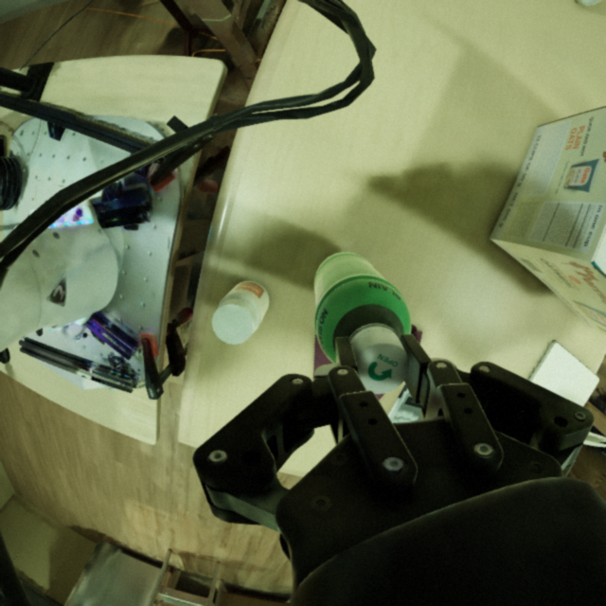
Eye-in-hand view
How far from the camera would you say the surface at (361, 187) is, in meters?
0.347 m
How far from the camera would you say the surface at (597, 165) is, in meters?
0.181 m
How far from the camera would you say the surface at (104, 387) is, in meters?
0.491 m
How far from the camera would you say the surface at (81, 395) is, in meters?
0.502 m
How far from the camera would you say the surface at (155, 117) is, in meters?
0.357 m
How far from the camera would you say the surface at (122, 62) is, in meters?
0.326 m
